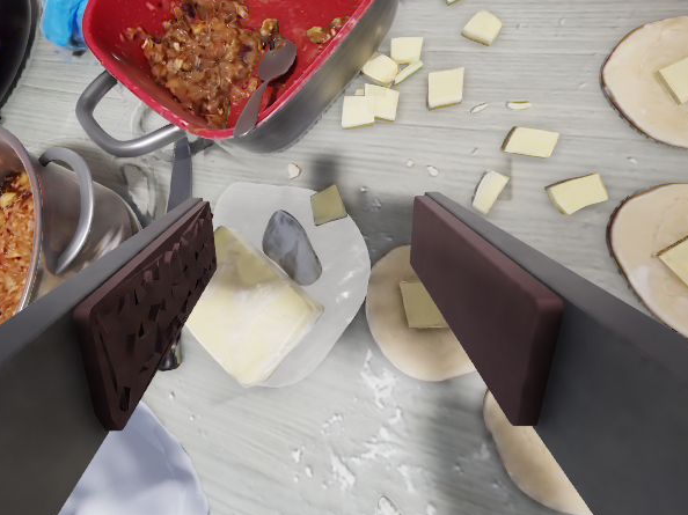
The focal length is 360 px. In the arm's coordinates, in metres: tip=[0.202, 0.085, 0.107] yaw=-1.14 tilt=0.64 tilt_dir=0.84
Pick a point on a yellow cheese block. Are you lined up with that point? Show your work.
Yellow cheese block: at (294, 286)
Going straight down, the gripper lands at: (386, 288)
Gap right in the picture ≈ -0.071 m
Gap up in the picture ≈ 0.004 m
Picture right, in the arm's axes = (cos(yaw), sin(yaw)) = (cos(-1.14), sin(-1.14)) = (0.418, -0.909)
Picture up, in the arm's axes = (-sin(yaw), cos(yaw)) = (0.909, 0.418)
Move = gap right * picture right + gap up * picture up = -0.071 * (0.418, -0.909) + 0.004 * (0.909, 0.418) = (-0.026, 0.066) m
New position = tip + move = (0.202, 0.085) + (-0.026, 0.066) = (0.176, 0.151) m
Distance to move = sqrt((-0.026)^2 + 0.066^2) = 0.071 m
Lined up (within 0.02 m)? 0.071 >= 0.02, so no
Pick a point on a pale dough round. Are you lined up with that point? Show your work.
Pale dough round: at (653, 211)
Going straight down, the gripper lands at: (386, 288)
Gap right in the picture ≈ 0.179 m
Gap up in the picture ≈ 0.044 m
Picture right, in the arm's axes = (cos(yaw), sin(yaw)) = (cos(-1.14), sin(-1.14)) = (0.418, -0.909)
Picture up, in the arm's axes = (-sin(yaw), cos(yaw)) = (0.909, 0.418)
Move = gap right * picture right + gap up * picture up = 0.179 * (0.418, -0.909) + 0.044 * (0.909, 0.418) = (0.115, -0.144) m
New position = tip + move = (0.202, 0.085) + (0.115, -0.144) = (0.317, -0.059) m
Distance to move = sqrt(0.115^2 + (-0.144)^2) = 0.184 m
Lined up (within 0.02 m)? 0.184 >= 0.02, so no
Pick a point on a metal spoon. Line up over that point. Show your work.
Metal spoon: at (269, 61)
Going straight down, the gripper lands at: (386, 288)
Gap right in the picture ≈ -0.100 m
Gap up in the picture ≈ 0.230 m
Picture right, in the arm's axes = (cos(yaw), sin(yaw)) = (cos(-1.14), sin(-1.14)) = (0.418, -0.909)
Picture up, in the arm's axes = (-sin(yaw), cos(yaw)) = (0.909, 0.418)
Move = gap right * picture right + gap up * picture up = -0.100 * (0.418, -0.909) + 0.230 * (0.909, 0.418) = (0.167, 0.187) m
New position = tip + move = (0.202, 0.085) + (0.167, 0.187) = (0.369, 0.272) m
Distance to move = sqrt(0.167^2 + 0.187^2) = 0.251 m
Lined up before the move (within 0.02 m)? 0.251 >= 0.02, so no
